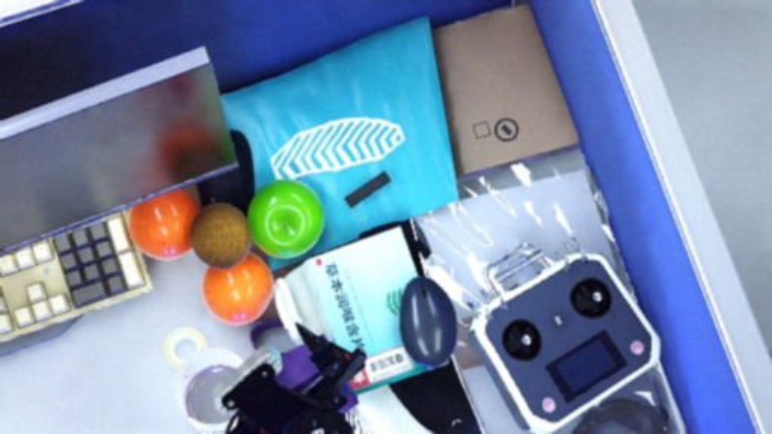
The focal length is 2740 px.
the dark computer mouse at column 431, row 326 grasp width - 0.2 feet.
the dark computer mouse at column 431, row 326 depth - 9.0 feet.
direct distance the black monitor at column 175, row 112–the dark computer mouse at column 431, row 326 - 1.3 feet.
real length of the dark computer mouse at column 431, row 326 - 0.3 feet.
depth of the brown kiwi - 9.1 feet.
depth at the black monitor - 8.2 feet.
